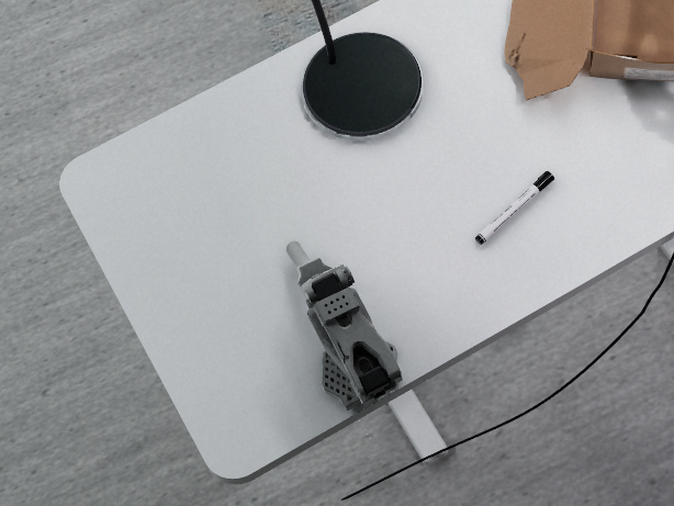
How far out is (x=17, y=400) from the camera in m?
3.085

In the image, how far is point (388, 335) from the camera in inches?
88.75

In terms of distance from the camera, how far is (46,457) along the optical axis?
3.031 meters

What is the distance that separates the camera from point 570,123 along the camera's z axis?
236.3cm

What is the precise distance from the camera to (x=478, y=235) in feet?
7.509

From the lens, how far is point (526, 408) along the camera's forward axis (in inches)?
116.72

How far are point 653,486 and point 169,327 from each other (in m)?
1.024

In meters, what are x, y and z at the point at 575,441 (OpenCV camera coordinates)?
(0.425, 0.337, 2.928)

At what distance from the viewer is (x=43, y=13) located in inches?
135.82

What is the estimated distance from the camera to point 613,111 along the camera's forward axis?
7.755 ft

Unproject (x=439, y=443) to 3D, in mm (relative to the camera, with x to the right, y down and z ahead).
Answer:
(182, 339, 2929)

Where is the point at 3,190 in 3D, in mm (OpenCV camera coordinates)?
(-649, -122, 3279)

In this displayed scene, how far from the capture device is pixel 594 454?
2913 mm
